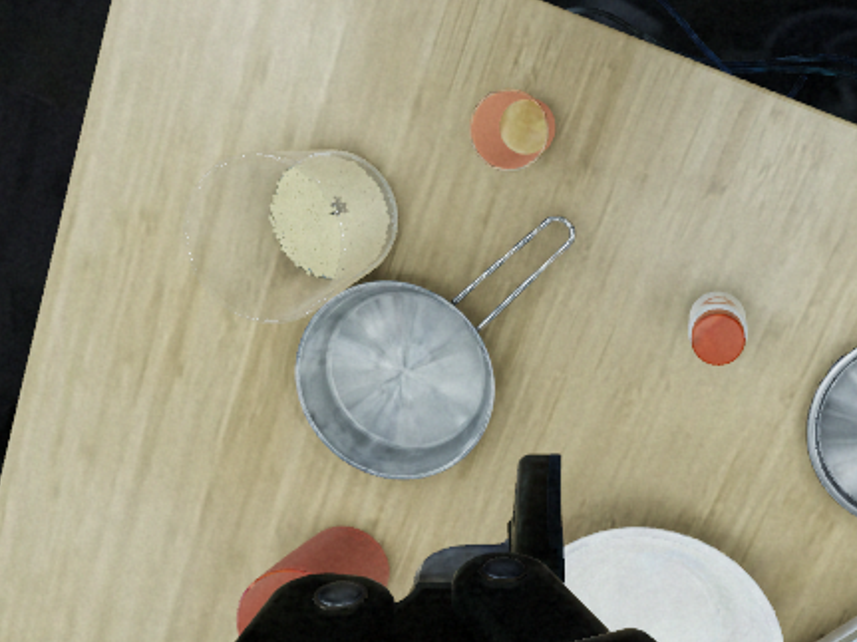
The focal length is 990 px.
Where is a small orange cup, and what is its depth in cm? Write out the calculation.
Pixel: (484, 126)
Edges: (480, 158), (538, 100)
Apparent size = sqrt((538 - 480)^2 + (158 - 100)^2) = 82 px
Actual size ≈ 4.3 cm
Depth = focal length * actual size / apparent size = 990 * 4.3 / 82 = 51.9 cm
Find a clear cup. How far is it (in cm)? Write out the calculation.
Pixel: (245, 277)
Edges: (184, 239), (395, 233)
Apparent size = sqrt((395 - 184)^2 + (239 - 233)^2) = 211 px
Actual size ≈ 11.6 cm
Depth = focal length * actual size / apparent size = 990 * 11.6 / 211 = 54.4 cm
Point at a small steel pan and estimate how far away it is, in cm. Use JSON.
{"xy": [410, 346], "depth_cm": 60.0}
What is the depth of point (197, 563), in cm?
66.4
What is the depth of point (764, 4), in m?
1.210
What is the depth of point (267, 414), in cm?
62.9
